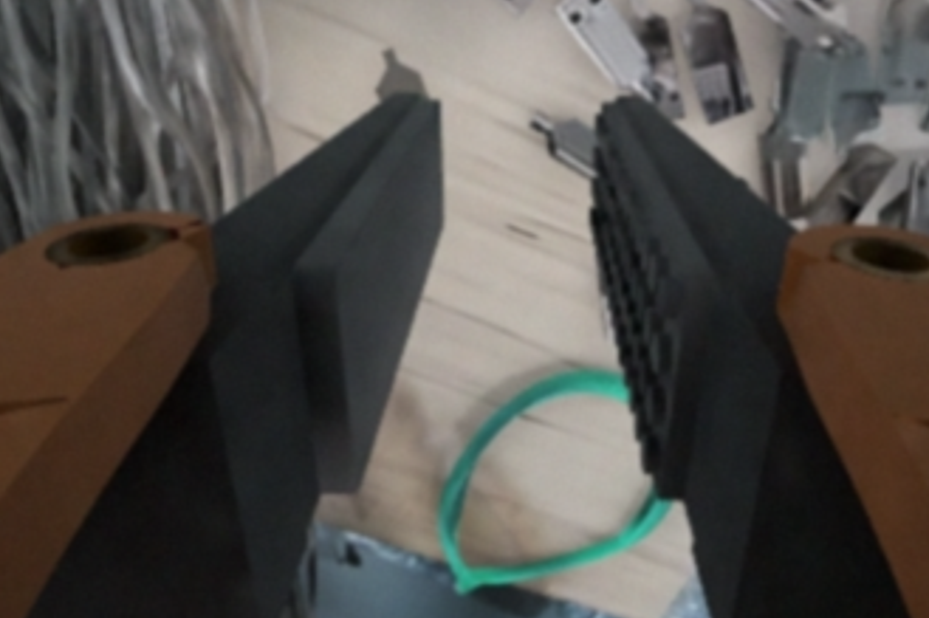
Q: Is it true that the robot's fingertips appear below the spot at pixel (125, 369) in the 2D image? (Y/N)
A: N.
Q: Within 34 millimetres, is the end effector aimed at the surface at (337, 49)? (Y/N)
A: N
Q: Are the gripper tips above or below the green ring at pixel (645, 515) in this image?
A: The gripper tips appear above the green ring at pixel (645, 515) in the image.
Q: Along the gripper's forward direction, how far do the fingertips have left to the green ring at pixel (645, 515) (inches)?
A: Close to 3.2 inches.
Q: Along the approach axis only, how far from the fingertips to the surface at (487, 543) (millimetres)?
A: 87 millimetres forward.
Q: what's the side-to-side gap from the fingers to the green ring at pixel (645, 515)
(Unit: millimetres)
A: Should be 43 millimetres to the right.
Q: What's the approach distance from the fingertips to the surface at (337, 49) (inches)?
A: About 3.5 inches along the axis.
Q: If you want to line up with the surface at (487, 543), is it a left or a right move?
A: From what I can see, left.
